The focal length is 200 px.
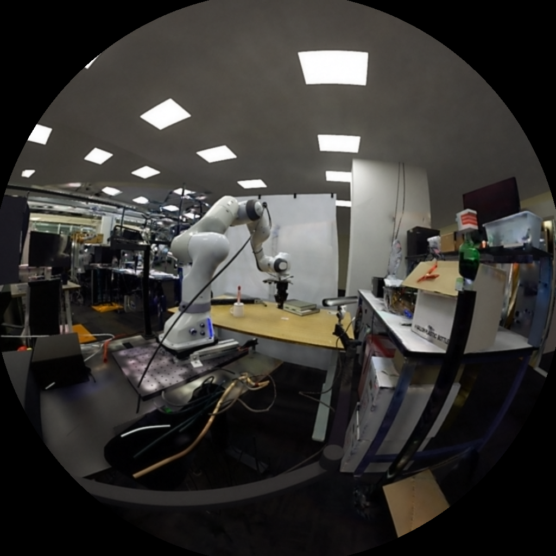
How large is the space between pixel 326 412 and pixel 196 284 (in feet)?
4.337

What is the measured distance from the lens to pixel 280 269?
114.3 cm

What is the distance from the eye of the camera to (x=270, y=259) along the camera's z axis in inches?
45.44

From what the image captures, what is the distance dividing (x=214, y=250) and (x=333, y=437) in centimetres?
57.7

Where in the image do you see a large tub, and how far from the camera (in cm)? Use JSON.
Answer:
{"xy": [494, 230], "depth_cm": 56.9}

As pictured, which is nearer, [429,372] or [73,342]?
[73,342]

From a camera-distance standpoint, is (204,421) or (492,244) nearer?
(204,421)

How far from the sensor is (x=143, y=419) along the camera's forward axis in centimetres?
28.6

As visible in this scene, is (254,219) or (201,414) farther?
(254,219)

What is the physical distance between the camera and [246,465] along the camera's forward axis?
27.34 inches

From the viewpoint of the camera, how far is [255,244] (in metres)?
1.084

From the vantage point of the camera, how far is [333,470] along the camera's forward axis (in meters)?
0.172

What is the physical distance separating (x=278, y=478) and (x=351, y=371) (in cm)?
31.1

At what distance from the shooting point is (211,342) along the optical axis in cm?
66.0

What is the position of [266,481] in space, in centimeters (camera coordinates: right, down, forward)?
(-1.4, 25.9, 15.5)

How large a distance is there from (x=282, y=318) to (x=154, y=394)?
100.0 cm

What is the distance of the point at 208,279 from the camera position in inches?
25.98

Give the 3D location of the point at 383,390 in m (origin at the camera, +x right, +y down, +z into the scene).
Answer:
(0.428, 0.455, 0.631)
